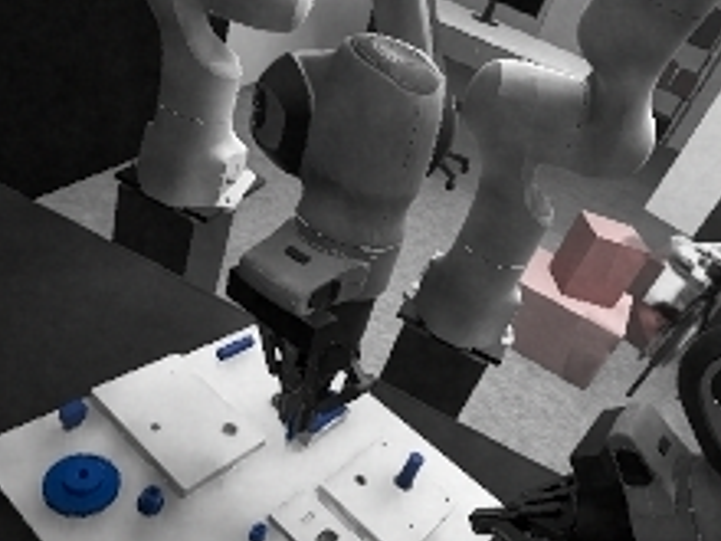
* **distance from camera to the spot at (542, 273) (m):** 2.40
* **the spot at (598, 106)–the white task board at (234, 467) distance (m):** 0.58
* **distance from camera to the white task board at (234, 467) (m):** 0.61
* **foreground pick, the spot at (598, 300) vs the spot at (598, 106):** spot at (598, 106)
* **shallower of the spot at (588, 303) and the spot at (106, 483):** spot at (106, 483)
